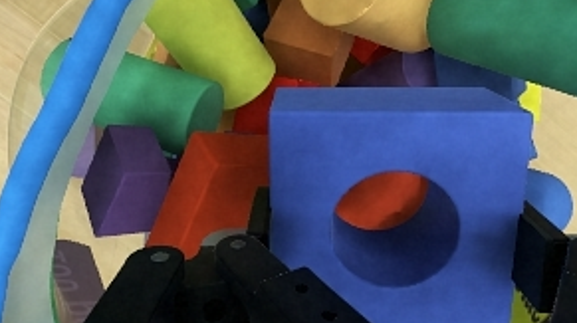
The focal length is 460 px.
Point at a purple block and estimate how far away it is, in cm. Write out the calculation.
Position in the image: (121, 175)
Opposite edges: (104, 235), (150, 127)
Apparent span = √((150 - 104)² + (235 - 127)²) = 117 px
Real span ≈ 4.5 cm
Distance from the camera = focal length × real span / apparent span = 460 × 4.5 / 117 = 17.7 cm
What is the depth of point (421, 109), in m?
0.132
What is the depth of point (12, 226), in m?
0.133
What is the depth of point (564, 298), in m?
0.086
